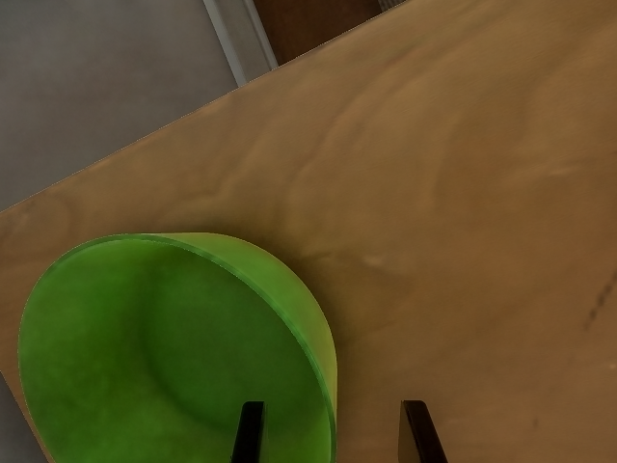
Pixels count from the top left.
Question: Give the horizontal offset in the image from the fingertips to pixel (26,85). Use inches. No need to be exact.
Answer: 9in to the left

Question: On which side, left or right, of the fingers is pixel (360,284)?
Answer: Right

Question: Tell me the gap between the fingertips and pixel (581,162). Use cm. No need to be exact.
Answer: 11cm

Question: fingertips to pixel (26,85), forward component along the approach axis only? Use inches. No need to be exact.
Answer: 11in

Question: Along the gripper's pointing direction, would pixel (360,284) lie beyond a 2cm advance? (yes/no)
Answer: Yes

